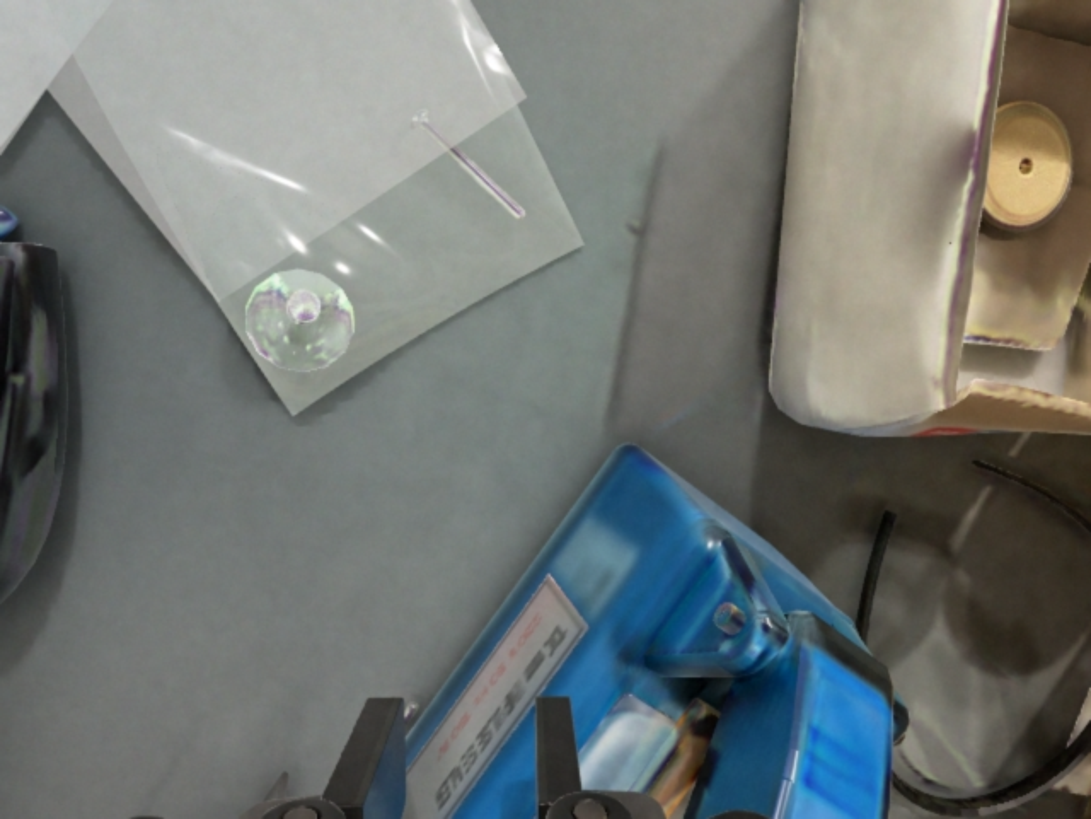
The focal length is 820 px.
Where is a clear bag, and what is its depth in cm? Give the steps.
Pixel: (420, 256)
Edges: (230, 323), (535, 143)
Size in pixels = √((535 − 230)² + (323 − 143)²) = 354 px
Actual size ≈ 10.5 cm
Depth = focal length × actual size / size in pixels = 820 × 10.5 / 354 = 24.3 cm
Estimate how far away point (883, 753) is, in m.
0.17
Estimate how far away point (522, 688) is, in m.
0.23
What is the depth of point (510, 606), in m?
0.27
